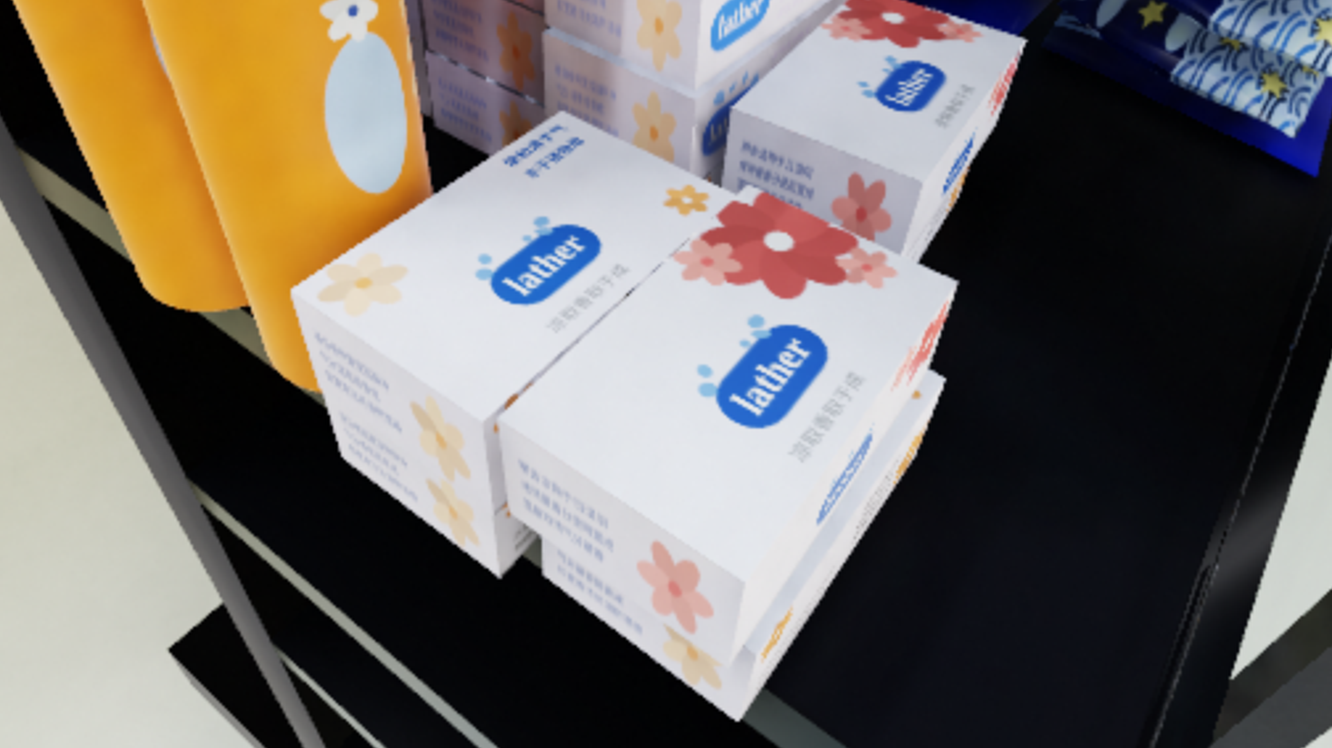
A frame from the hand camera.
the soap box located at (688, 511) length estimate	10.3 cm
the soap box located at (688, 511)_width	6.7 cm
